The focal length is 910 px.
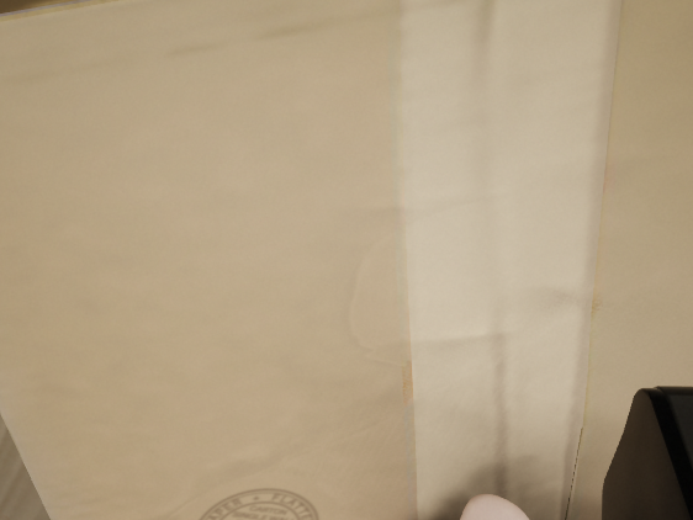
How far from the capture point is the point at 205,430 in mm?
340

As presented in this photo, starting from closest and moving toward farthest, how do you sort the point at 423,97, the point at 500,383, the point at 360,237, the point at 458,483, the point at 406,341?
the point at 423,97 < the point at 360,237 < the point at 406,341 < the point at 500,383 < the point at 458,483

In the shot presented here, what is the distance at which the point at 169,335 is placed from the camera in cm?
31.1

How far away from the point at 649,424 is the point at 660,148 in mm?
240

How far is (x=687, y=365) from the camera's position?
373mm

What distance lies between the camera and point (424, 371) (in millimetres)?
344

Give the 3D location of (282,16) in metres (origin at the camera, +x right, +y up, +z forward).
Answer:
(-0.018, 0.068, 0.253)

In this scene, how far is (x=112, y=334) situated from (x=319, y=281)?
0.237ft

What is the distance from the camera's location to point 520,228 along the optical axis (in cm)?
31.4

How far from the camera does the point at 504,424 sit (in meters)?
0.371

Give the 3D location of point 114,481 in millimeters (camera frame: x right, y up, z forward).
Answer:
(-89, -85, 346)

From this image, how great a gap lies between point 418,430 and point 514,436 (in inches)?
1.70

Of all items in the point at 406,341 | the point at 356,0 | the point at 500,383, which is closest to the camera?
the point at 356,0

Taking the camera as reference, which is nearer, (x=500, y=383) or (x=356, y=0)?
(x=356, y=0)

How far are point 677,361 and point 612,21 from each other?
15.8 cm

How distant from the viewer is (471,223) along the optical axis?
0.308 m

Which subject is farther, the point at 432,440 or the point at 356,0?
the point at 432,440

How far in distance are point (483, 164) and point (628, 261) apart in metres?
0.078

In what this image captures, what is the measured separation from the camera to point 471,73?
0.899 ft

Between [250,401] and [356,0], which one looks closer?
[356,0]

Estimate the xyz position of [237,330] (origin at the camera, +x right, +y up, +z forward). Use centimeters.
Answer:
(-3.8, -2.5, 31.5)

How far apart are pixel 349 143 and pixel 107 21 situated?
0.080 m

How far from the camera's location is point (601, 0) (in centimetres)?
26.9
